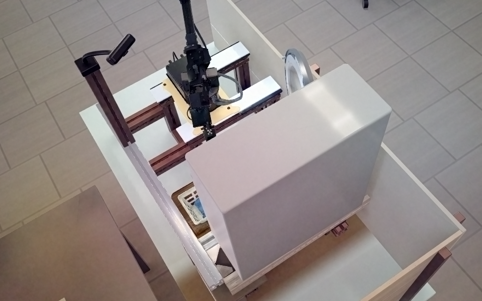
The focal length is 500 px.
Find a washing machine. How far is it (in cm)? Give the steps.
Position in the image: (309, 176)
Edges: (208, 221), (389, 106)
Size in pixels = √((389 - 208)² + (221 - 106)²) = 214 px
Physical size ≈ 43.4 cm
Distance = focal length · physical size / size in pixels = 500 · 43.4 / 214 = 101.4 cm
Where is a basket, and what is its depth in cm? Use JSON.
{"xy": [184, 194], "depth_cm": 135.1}
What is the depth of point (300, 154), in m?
0.900
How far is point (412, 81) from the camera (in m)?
2.605
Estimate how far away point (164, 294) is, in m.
2.145
